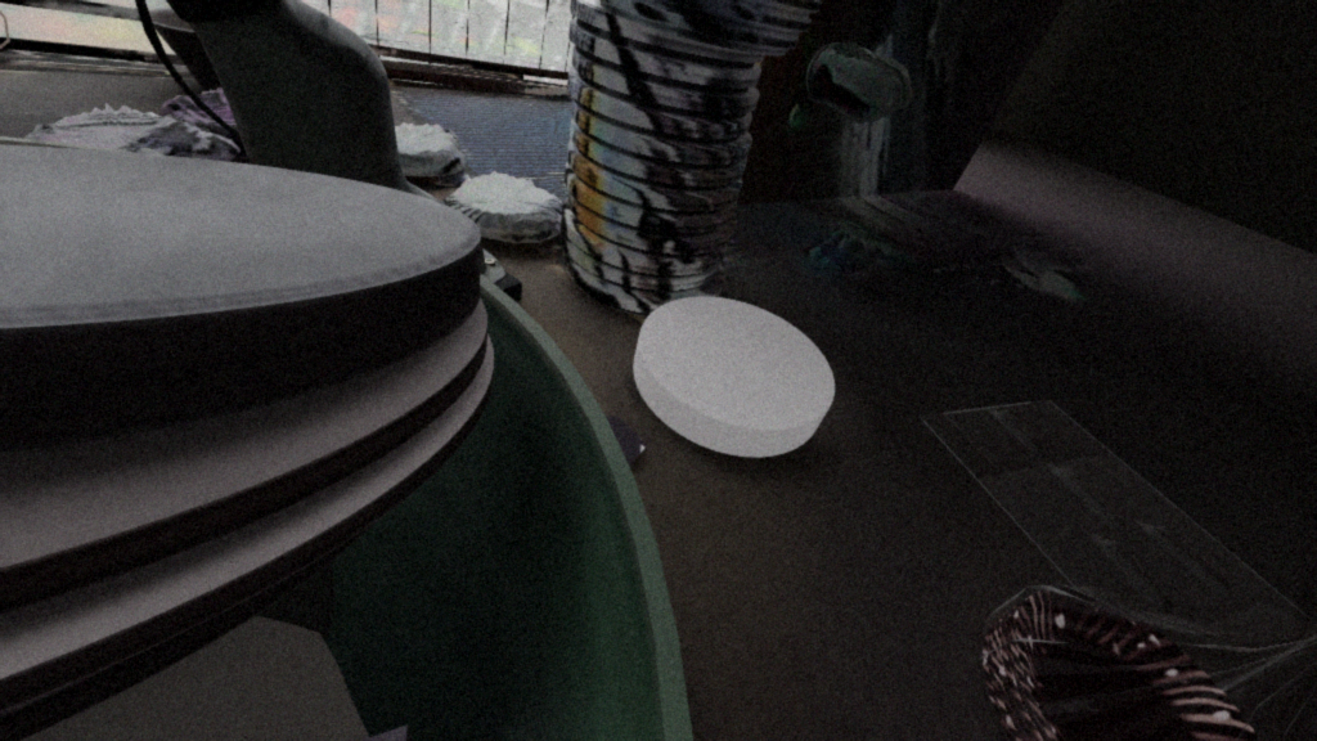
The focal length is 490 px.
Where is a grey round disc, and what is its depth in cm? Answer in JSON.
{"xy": [270, 308], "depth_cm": 8.9}
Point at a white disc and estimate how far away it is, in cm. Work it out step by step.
Position in the image: (693, 351)
Edges: (640, 331), (821, 421)
Size in pixels = √((821 − 640)² + (421 − 331)²) = 202 px
Physical size ≈ 20.4 cm
Distance = focal length × physical size ÷ size in pixels = 490 × 20.4 ÷ 202 = 49.5 cm
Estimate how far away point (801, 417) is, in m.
0.473
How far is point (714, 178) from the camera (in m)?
0.559
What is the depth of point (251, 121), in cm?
35.7
